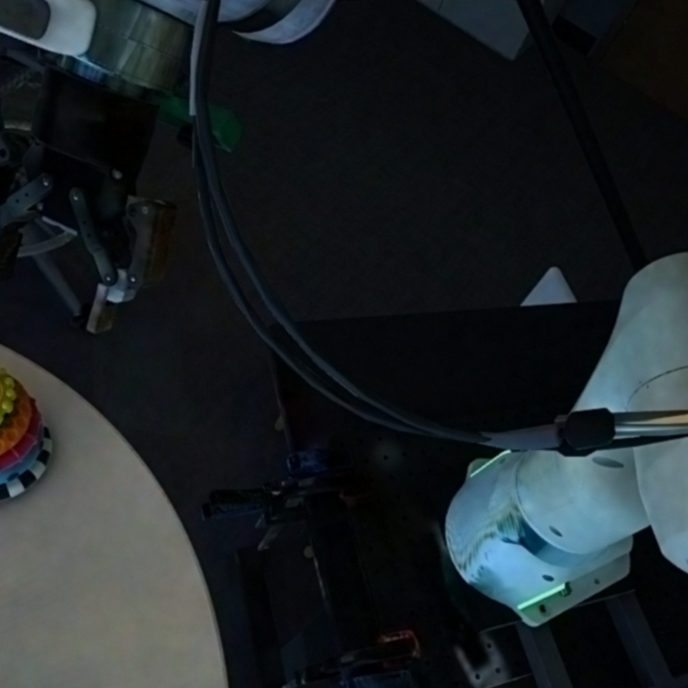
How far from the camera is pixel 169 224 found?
46.3 centimetres

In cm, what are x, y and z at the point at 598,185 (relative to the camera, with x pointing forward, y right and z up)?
(91.8, 34.3, 21.4)

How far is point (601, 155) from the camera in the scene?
88.7 cm

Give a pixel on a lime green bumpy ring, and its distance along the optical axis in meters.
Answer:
(5, 397), 0.577 meters

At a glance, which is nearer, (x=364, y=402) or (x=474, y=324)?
(x=364, y=402)

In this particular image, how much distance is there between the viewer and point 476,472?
77.7cm

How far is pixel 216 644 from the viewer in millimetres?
635

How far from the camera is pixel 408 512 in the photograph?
0.798m

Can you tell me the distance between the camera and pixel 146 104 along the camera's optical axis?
0.441m

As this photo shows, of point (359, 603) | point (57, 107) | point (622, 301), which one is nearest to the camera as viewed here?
point (57, 107)

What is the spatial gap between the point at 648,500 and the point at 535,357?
0.549m

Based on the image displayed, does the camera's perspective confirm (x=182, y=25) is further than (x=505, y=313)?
No

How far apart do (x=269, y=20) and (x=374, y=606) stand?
58.8 cm

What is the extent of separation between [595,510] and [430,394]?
36.7 centimetres

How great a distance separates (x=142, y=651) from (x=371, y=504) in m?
0.292

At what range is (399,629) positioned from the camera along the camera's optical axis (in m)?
0.724

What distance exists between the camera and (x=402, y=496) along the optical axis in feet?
2.648

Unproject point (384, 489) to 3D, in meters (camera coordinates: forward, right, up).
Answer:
(0.806, 0.048, -0.172)
